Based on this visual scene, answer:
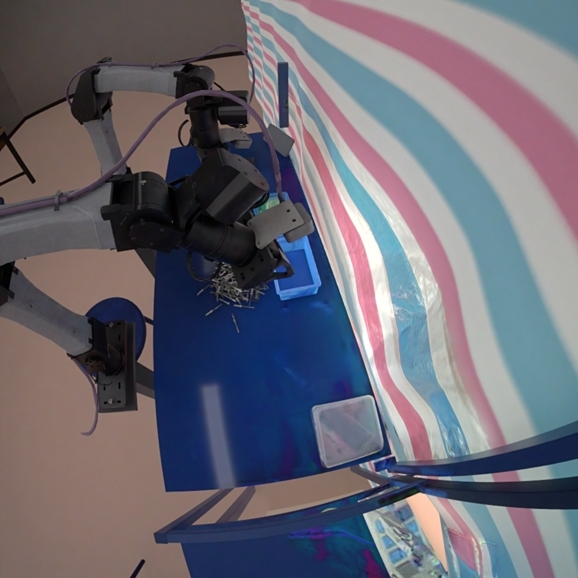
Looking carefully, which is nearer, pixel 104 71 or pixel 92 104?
pixel 104 71

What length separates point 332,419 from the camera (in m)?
0.535

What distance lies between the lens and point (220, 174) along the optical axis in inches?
10.53

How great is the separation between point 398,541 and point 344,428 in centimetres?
25.3

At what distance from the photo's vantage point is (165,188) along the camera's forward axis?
0.945 ft

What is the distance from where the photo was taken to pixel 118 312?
3.119 feet

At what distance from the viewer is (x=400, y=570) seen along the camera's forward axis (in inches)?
13.95

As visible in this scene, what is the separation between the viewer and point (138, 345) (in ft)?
2.934

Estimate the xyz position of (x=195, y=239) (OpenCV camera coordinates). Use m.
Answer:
(-0.106, -0.056, 0.316)

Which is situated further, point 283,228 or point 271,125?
point 271,125

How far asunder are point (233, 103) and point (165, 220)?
367mm

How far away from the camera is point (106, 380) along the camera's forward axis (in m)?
0.525

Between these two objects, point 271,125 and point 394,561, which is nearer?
point 394,561

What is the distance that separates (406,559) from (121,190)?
0.764 meters

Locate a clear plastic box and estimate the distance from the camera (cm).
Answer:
(347, 431), 52.3 cm

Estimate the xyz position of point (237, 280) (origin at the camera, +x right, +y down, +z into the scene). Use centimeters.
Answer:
(-7.1, -1.2, 39.7)

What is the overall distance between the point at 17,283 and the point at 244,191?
1.084 ft

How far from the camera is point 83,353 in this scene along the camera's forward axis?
1.358 feet
